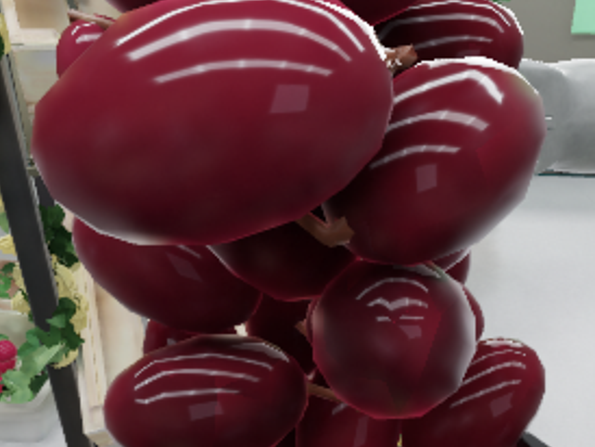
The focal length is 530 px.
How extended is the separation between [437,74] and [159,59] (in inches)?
0.93

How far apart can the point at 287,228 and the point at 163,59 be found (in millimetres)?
23

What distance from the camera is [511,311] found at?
5.372 ft

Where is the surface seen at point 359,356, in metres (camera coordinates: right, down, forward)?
(0.006, 0.012, 0.045)

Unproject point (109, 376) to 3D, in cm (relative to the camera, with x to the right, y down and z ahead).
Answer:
(-25.2, 21.8, 79.8)

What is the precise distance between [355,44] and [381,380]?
0.091ft

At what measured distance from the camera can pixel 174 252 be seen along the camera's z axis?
6.9 centimetres

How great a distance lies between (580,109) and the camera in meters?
0.392

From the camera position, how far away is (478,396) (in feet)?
0.249

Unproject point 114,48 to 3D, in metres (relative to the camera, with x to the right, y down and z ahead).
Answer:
(-0.011, -0.011, 0.034)

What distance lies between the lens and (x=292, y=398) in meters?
0.073

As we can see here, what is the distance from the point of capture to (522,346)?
0.080 m

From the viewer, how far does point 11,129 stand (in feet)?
1.812

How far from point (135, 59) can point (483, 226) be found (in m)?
0.030

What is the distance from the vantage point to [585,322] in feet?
5.097

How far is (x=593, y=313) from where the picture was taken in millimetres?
1596
